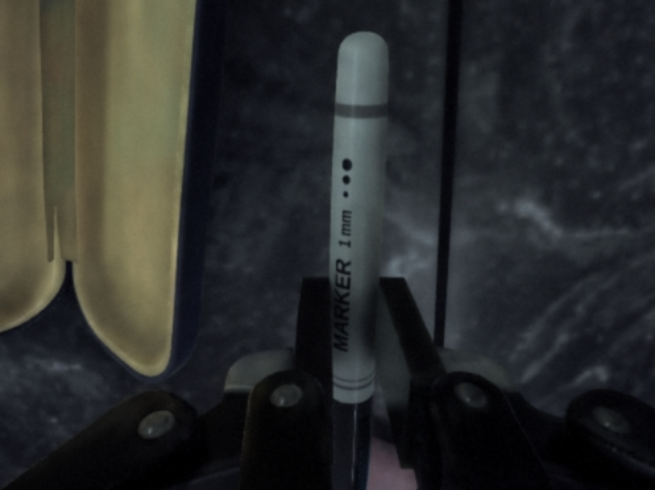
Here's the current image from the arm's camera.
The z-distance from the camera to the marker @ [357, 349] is 0.117 m.
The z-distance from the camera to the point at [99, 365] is 0.201 m.
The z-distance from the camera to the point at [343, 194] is 0.103 m.
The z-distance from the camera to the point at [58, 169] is 0.160 m.
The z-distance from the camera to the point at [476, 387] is 0.077 m.
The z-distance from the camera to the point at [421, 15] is 0.159 m.
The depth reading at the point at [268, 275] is 0.191 m.
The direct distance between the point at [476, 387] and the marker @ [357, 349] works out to 0.043 m.
